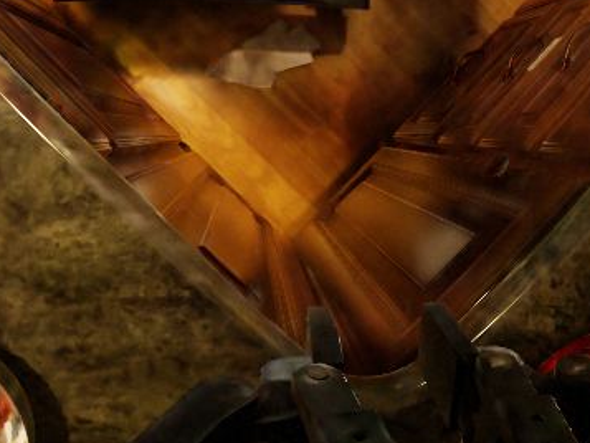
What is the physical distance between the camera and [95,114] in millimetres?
540

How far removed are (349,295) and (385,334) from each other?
152 millimetres

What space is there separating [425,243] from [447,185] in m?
0.11

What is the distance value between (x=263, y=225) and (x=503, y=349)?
3.150 feet

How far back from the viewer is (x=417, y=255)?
61.0 cm

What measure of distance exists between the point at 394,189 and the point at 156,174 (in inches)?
16.88

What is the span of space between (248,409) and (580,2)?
91.9 centimetres

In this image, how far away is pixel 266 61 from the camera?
4.022ft

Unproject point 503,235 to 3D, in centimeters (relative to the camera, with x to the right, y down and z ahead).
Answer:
(18.0, 1.2, 48.6)

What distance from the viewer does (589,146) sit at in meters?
0.47

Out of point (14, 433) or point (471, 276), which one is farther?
point (471, 276)

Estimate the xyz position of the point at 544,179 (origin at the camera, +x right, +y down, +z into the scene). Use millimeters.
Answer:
(225, -38, 498)

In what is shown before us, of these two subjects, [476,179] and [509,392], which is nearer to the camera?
[509,392]

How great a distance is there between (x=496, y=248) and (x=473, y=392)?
376 millimetres

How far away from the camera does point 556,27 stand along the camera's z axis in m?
0.82

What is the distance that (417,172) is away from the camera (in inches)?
32.59

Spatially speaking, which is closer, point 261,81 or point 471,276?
point 471,276

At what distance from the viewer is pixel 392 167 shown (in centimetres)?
96.4

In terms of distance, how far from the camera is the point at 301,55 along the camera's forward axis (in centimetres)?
123.0

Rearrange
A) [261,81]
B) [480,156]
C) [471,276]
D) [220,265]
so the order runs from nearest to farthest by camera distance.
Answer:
[471,276]
[220,265]
[480,156]
[261,81]

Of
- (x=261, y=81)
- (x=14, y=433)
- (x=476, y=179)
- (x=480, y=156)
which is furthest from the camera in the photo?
(x=261, y=81)

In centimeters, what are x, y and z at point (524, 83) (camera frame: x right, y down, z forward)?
(31.6, -18.8, 75.0)

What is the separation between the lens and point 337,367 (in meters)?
0.13
